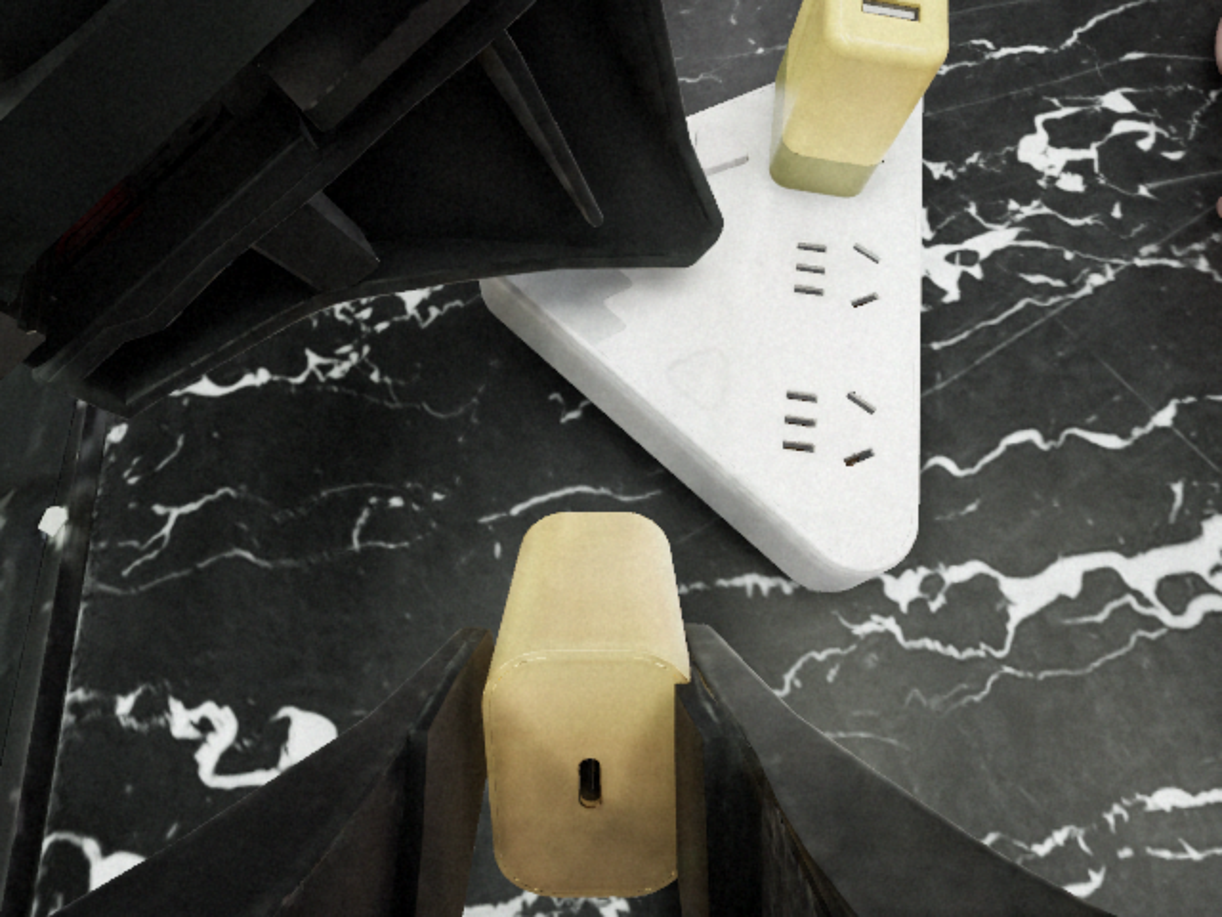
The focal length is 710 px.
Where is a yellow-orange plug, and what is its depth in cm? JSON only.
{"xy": [547, 702], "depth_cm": 9.0}
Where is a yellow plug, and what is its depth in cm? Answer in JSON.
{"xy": [827, 106], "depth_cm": 15.8}
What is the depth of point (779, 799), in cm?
6.0
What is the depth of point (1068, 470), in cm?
18.8
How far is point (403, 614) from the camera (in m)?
0.20
